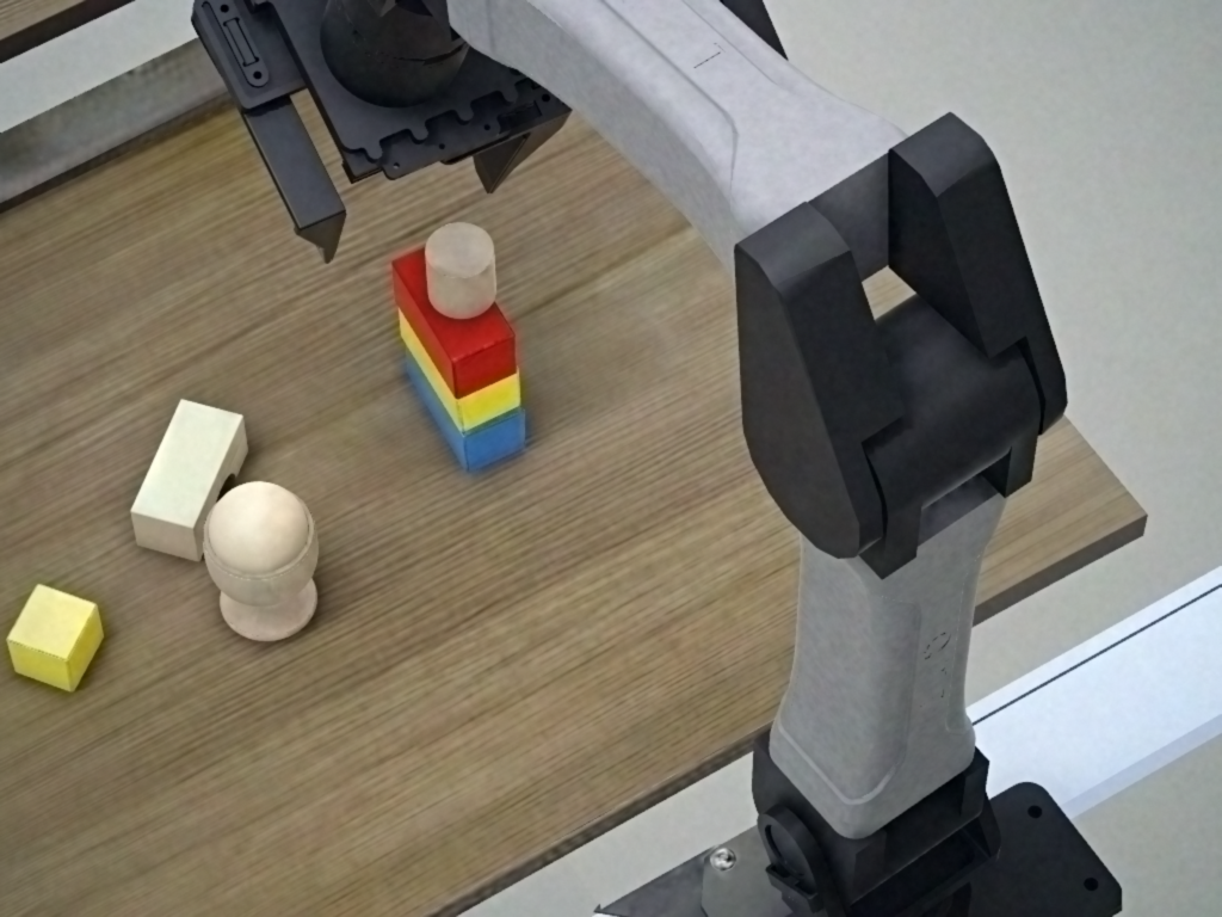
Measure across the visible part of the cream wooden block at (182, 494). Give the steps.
Real size ≈ 6.7 cm
Edge pixels: (158, 550), (220, 409)
Size in pixels = √((220 − 158)² + (550 − 409)²) = 154 px
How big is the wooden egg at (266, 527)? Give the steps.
Real size ≈ 4.1 cm
Edge pixels: (209, 527), (307, 527)
Size in pixels = 307 − 209 = 98 px
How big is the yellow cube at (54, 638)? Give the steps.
Real size ≈ 4.0 cm
Edge pixels: (34, 678), (75, 597)
Size in pixels = √((75 − 34)² + (678 − 597)²) = 91 px
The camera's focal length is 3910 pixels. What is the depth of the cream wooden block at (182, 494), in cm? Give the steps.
Depth = focal length × real size ÷ size in pixels = 3910 × 6.7 ÷ 154 = 170.1 cm
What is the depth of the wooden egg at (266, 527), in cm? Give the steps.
Depth = focal length × real size ÷ size in pixels = 3910 × 4.1 ÷ 98 = 163.6 cm
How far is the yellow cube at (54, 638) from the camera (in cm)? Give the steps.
Depth = focal length × real size ÷ size in pixels = 3910 × 4.0 ÷ 91 = 171.9 cm
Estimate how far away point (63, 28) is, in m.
1.71
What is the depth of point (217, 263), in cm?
179.1
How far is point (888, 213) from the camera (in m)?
1.28
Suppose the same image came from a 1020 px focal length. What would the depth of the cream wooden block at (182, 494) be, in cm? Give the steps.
Depth = focal length × real size ÷ size in pixels = 1020 × 6.7 ÷ 154 = 44.4 cm
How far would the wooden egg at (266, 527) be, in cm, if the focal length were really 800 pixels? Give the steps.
Depth = focal length × real size ÷ size in pixels = 800 × 4.1 ÷ 98 = 33.5 cm
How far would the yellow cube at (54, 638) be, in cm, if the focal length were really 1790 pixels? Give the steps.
Depth = focal length × real size ÷ size in pixels = 1790 × 4.0 ÷ 91 = 78.7 cm
